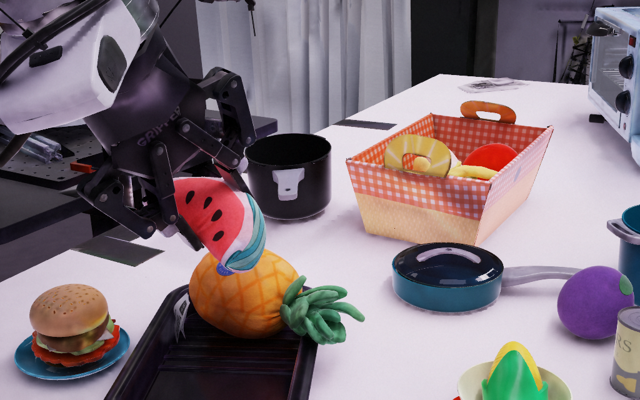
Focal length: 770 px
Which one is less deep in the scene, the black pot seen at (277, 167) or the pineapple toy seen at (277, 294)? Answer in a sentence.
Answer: Depth-wise, of the black pot seen at (277, 167) and the pineapple toy seen at (277, 294), the nearer is the pineapple toy.
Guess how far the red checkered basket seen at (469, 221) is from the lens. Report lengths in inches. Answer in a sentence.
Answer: Along the camera's viewing axis, the red checkered basket seen at (469, 221) is 34.0 inches out.
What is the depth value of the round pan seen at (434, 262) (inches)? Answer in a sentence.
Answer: Along the camera's viewing axis, the round pan seen at (434, 262) is 31.0 inches out.
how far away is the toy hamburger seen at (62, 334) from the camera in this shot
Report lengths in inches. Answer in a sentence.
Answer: The toy hamburger seen at (62, 334) appears at a camera distance of 25.6 inches.
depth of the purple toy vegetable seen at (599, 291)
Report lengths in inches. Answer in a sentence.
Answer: The purple toy vegetable seen at (599, 291) sits 27.0 inches from the camera.
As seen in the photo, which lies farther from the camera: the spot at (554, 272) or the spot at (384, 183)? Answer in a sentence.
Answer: Of the spot at (554, 272) and the spot at (384, 183), the more remote from the camera is the spot at (384, 183).
